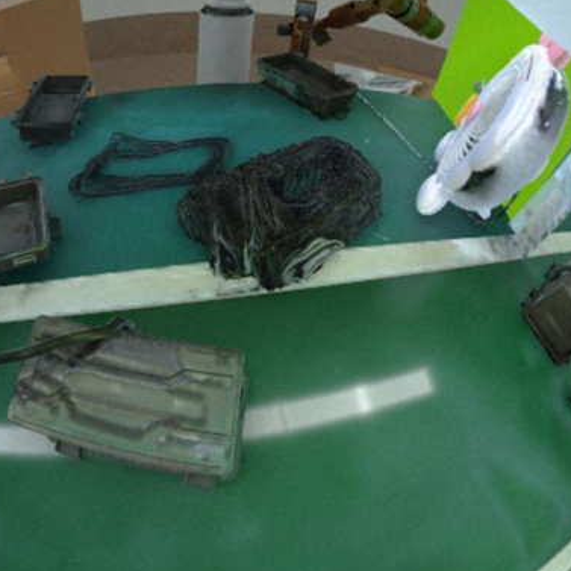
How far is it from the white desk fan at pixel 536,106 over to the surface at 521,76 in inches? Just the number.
1.8
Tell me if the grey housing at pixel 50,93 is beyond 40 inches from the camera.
No
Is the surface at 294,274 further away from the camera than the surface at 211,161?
No
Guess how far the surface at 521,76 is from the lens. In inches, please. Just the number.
10.0
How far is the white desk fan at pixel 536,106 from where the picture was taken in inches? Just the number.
9.5
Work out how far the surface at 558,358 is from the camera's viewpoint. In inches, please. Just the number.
13.8
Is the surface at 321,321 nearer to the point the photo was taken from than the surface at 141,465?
No
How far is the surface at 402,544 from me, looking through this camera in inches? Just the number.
9.3
